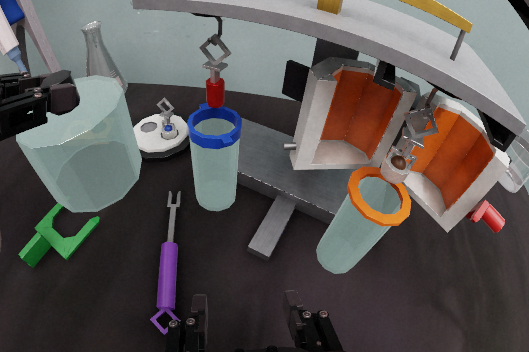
### How far do you have to raise or lower the gripper, in its own frame, to point straight at the surface at [178, 209] in meters?
up 0.013 metres

### Tell me which way, left or right, the TCP should go for the fork at [164, 278].
left

### Approach-axis distance from fingertips to the cup at [210, 168], please. (Unit: meters)
0.104 metres

